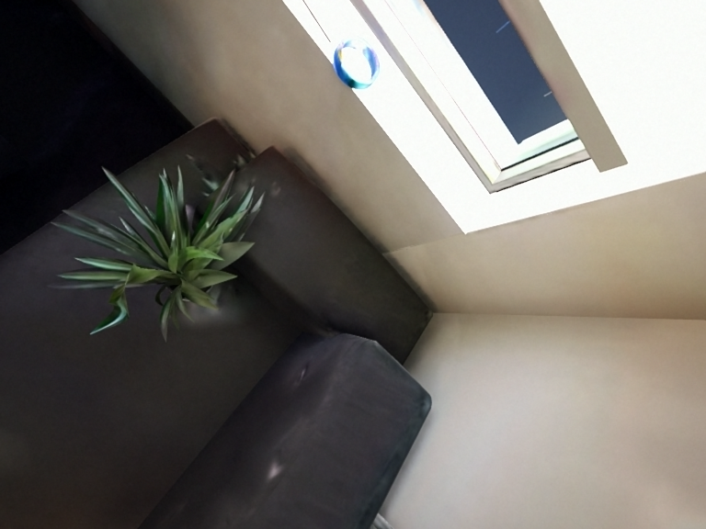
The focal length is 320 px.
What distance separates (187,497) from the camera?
2.326 feet

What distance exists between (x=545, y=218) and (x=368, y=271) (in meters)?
0.457

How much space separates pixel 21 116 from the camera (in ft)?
3.382

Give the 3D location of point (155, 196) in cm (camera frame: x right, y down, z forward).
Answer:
(-53.4, -18.3, 86.9)

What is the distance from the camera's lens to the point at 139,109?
119.1cm

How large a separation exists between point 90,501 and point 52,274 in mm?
529

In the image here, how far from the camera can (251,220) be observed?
0.735m

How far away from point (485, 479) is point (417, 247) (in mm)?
543

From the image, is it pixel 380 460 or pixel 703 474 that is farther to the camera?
pixel 380 460

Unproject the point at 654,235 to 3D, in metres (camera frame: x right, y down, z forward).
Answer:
(0.465, -0.045, 0.494)

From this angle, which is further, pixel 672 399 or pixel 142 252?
pixel 142 252

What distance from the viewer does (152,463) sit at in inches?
31.11

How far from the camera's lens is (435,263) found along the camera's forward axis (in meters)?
0.899

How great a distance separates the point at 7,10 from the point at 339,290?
1422 mm

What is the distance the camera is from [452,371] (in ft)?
2.818

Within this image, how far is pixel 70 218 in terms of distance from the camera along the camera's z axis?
78.2cm

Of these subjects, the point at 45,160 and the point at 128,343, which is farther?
the point at 45,160
